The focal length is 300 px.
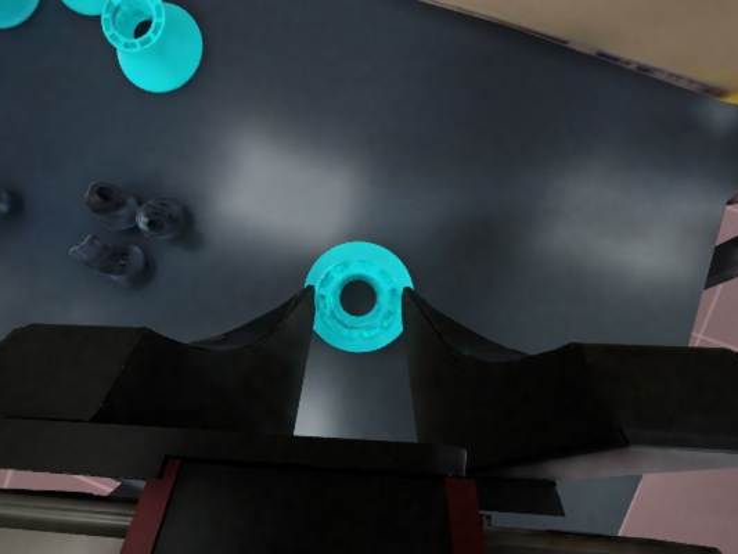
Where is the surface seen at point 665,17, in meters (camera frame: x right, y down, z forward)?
(0.160, -0.142, 0.180)

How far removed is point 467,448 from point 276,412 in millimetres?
58

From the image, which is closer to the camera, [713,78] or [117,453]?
[117,453]

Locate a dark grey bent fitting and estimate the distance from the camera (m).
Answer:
(108, 209), 0.171 m

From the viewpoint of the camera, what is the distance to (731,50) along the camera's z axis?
0.612ft

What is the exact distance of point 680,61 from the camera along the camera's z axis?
20.0cm

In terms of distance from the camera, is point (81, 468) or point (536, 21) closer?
point (81, 468)

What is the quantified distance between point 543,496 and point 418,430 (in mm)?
52

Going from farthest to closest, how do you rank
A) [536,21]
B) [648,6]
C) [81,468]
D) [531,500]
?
[536,21] > [648,6] > [531,500] > [81,468]

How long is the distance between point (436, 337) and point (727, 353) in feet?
0.19

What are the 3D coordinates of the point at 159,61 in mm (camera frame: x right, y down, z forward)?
(-140, -143, 186)

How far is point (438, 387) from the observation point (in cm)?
8.9

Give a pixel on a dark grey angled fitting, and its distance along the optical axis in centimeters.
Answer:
(110, 262), 17.5 centimeters

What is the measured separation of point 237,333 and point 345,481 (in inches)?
2.58

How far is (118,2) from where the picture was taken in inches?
6.85

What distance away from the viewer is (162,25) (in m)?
0.17

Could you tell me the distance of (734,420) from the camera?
3.2 cm

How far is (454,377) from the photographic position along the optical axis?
75 mm

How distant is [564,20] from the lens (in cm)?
19.6
